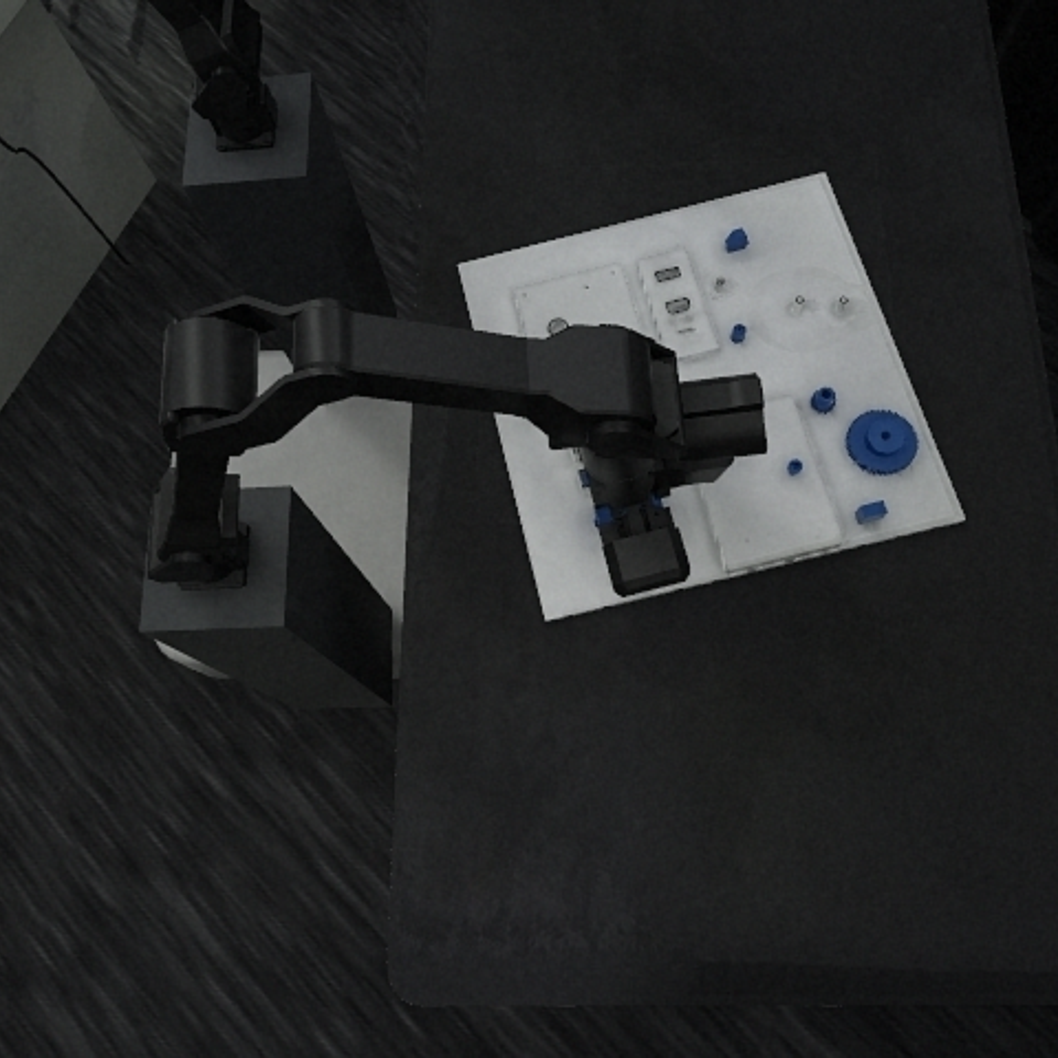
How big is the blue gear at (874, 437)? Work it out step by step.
Actual span ≈ 6.2 cm
Edge pixels: (856, 418), (905, 468)
Span in the image = √((905 − 856)² + (468 − 418)²) = 70 px
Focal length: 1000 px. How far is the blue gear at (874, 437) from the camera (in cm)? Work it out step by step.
Distance from the camera = focal length × actual span / span in the image = 1000 × 6.2 / 70 = 88.6 cm
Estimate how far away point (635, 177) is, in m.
1.04
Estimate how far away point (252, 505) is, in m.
0.97
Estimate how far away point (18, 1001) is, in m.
1.56
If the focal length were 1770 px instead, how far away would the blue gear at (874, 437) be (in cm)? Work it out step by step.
Distance from the camera = focal length × actual span / span in the image = 1770 × 6.2 / 70 = 156.8 cm
